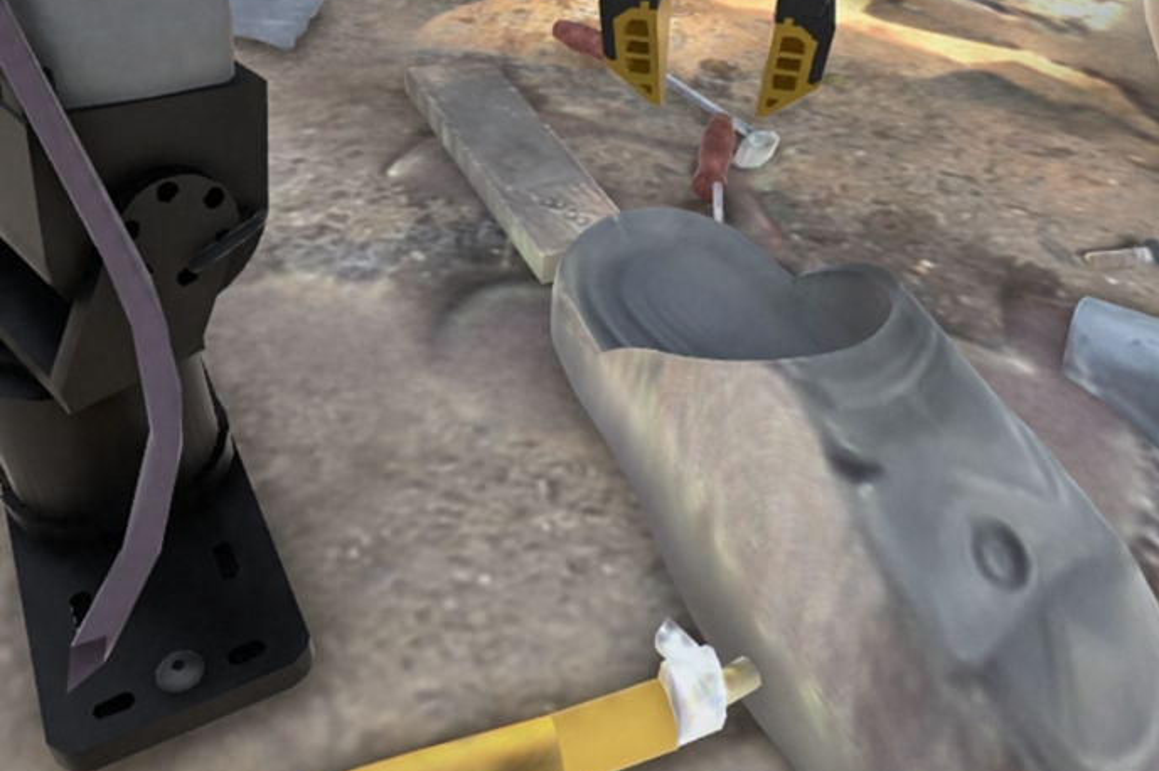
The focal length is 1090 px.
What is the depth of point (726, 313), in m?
0.414
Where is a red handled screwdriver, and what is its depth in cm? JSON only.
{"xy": [716, 150], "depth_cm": 54.6}
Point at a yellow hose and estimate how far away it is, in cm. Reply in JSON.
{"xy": [676, 721], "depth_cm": 29.8}
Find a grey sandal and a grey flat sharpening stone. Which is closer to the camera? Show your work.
Grey sandal: at (795, 507), depth ~ 29.5 cm
Grey flat sharpening stone: at (533, 189), depth ~ 51.2 cm
Compare the depths: 29.5 < 51.2
Closer: grey sandal
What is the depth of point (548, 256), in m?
0.471
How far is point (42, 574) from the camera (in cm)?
32.5
